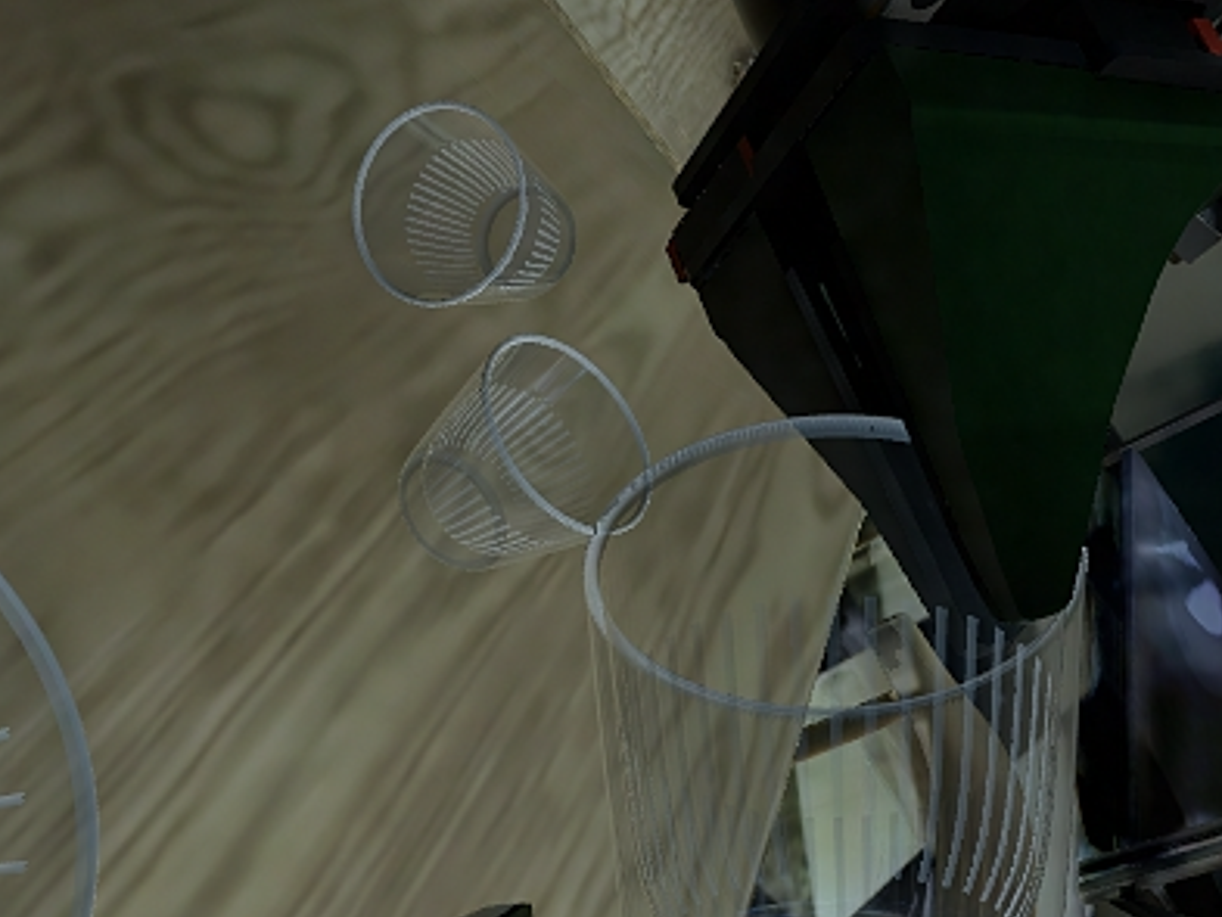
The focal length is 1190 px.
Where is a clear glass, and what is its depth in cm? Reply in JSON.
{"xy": [797, 691], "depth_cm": 15.9}
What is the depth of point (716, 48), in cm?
95.7
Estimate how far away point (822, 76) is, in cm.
17.4
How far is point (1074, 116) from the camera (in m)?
0.186
